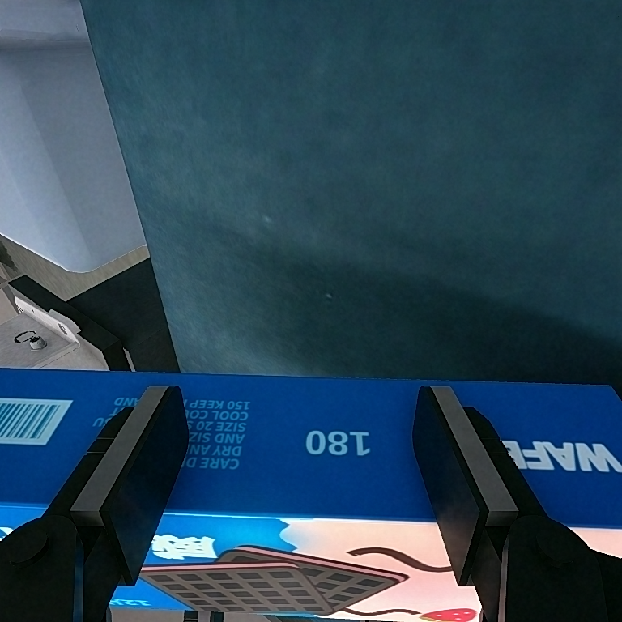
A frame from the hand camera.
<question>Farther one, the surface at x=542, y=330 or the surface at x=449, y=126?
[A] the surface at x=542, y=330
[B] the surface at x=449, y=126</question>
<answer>[A]</answer>
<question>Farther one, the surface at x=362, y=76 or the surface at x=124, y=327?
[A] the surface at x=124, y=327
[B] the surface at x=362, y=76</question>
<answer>[A]</answer>
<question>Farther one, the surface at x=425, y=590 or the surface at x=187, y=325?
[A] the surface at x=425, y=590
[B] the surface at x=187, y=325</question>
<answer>[B]</answer>
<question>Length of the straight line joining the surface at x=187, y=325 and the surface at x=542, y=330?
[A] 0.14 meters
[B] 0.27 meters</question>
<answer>[B]</answer>
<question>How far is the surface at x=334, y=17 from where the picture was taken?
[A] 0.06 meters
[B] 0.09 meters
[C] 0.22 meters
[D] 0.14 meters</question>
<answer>[D]</answer>
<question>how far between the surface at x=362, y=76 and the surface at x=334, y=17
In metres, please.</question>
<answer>0.02 meters</answer>
